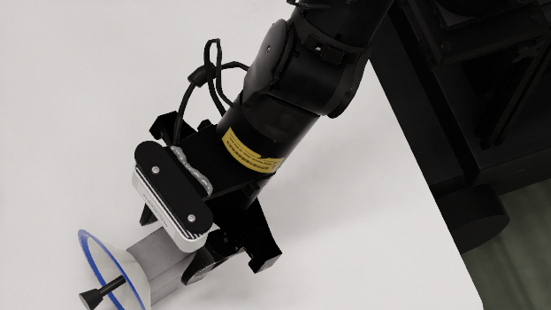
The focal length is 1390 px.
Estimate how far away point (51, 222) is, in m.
1.18
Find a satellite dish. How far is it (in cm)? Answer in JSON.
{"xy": [162, 259], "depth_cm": 111.2}
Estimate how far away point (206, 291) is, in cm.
117.8
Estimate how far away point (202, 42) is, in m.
1.26
